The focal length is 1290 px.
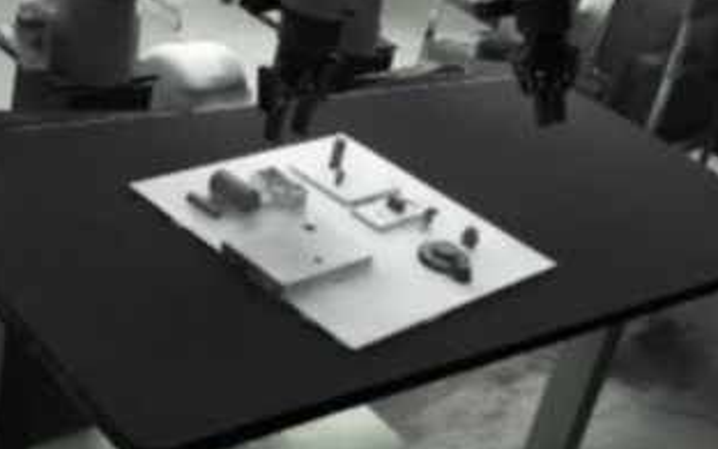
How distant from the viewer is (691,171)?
2.023 meters

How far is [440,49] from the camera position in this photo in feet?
10.810

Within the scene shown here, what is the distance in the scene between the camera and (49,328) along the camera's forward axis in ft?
4.174

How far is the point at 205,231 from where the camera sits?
1.496m

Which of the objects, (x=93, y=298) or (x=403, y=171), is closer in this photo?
(x=93, y=298)

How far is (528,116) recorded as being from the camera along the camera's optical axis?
2.071m

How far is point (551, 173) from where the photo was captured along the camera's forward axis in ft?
6.197

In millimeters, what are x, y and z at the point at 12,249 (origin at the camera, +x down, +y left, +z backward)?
(27, 371, -1380)

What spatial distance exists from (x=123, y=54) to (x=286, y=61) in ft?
1.283

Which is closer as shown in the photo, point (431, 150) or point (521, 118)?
point (431, 150)

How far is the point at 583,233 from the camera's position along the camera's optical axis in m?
1.737

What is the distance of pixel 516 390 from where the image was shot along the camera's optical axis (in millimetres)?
3076

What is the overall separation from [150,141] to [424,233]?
0.380 m

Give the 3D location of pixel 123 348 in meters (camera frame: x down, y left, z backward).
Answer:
(0.122, 0.232, -1.271)

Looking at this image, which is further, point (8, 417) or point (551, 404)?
point (551, 404)

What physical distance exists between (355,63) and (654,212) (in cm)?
57.1

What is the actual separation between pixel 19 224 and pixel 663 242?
86.6cm
